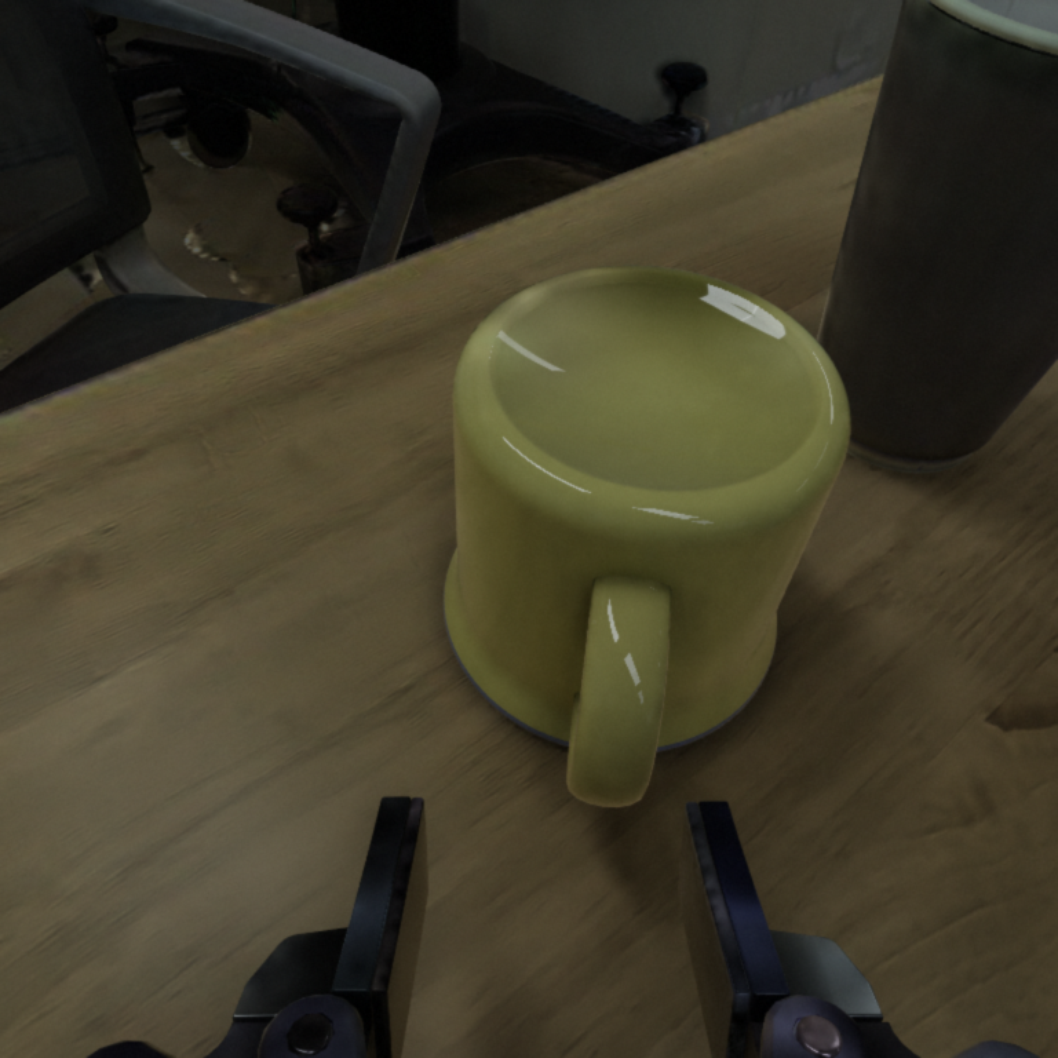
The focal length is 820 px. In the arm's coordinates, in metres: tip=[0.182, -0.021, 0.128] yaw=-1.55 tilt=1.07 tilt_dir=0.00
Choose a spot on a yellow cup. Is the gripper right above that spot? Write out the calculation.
Yellow cup: pixel (609, 464)
Spot straight below the gripper: (538, 919)
Offset right in the picture ≈ 0.010 m
Offset up in the picture ≈ 0.060 m
Picture right, in the arm's axes = (cos(yaw), sin(yaw)) = (cos(-1.55), sin(-1.55)) = (0.021, -1.000)
Picture up, in the arm's axes = (-sin(yaw), cos(yaw)) = (1.000, 0.021)
Move = offset right × picture right + offset up × picture up = 0.010 × (0.021, -1.000) + 0.060 × (1.000, 0.021) = (0.060, -0.009) m
Target = tip + move = (0.182, -0.021) + (0.060, -0.009) = (0.242, -0.030) m
Length of the move = √(0.060² + (-0.009)²) = 0.061 m
Lined up (within 0.02 m)? 0.061 ≥ 0.02, so no
